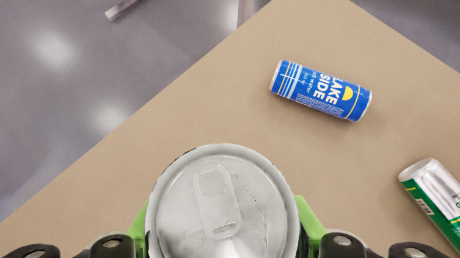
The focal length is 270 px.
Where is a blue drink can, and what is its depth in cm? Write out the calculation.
Location: (350, 95)
Opposite edges: (274, 74), (367, 108)
Apparent size = √((367 - 274)² + (108 - 74)²) = 99 px
Actual size ≈ 13.3 cm
Depth = focal length × actual size / apparent size = 270 × 13.3 / 99 = 36.3 cm
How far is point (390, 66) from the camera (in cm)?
44.5
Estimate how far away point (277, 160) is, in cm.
38.9
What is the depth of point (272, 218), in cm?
9.4
